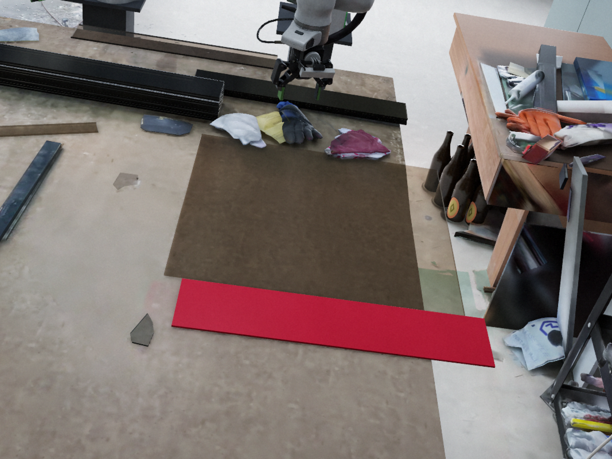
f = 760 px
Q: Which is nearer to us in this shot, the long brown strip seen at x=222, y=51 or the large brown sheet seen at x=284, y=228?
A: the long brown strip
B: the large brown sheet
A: B
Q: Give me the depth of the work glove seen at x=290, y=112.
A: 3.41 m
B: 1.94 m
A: B
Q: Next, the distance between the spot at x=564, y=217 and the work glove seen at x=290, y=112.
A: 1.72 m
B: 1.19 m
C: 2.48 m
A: A
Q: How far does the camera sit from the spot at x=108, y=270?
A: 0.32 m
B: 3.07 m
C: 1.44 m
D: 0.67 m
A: C
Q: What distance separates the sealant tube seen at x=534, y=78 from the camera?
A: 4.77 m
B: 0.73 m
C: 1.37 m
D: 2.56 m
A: D
